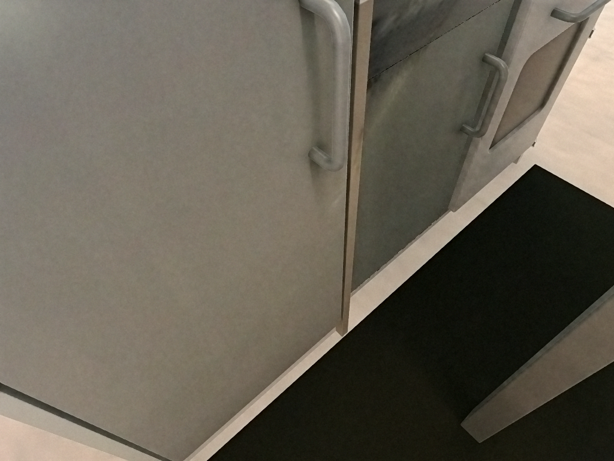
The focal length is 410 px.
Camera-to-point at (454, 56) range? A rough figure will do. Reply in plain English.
Estimated at 0.39 m.

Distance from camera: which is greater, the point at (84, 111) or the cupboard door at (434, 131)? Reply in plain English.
Looks like the cupboard door at (434, 131).

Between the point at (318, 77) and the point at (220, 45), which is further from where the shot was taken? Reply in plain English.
the point at (318, 77)

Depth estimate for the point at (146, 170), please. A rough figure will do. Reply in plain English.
It's roughly 0.20 m from the lens.

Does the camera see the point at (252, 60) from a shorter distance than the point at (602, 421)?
Yes.

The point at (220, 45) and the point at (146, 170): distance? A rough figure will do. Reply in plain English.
I get 0.07 m.

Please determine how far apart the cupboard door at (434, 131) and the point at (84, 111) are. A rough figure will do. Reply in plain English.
Somewhere around 0.38 m.

